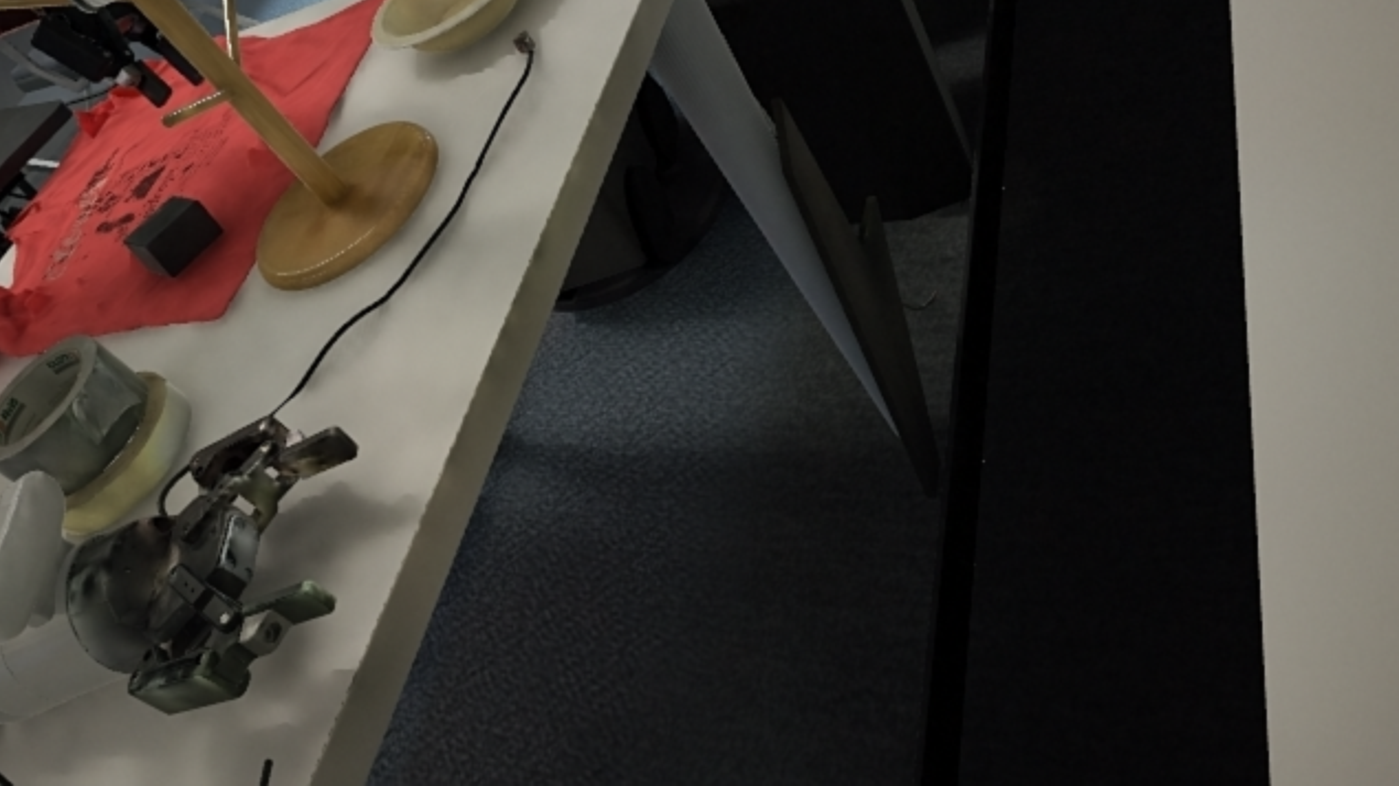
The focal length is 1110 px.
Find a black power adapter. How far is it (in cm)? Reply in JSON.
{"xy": [166, 252], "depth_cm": 88.5}
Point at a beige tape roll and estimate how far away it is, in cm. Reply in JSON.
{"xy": [115, 500], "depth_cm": 71.3}
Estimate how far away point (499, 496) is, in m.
1.625
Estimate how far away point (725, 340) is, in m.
1.595
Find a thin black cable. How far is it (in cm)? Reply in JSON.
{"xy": [523, 38], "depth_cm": 85.8}
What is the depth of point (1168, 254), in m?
1.309
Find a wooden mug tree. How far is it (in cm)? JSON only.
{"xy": [342, 188], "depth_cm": 82.9}
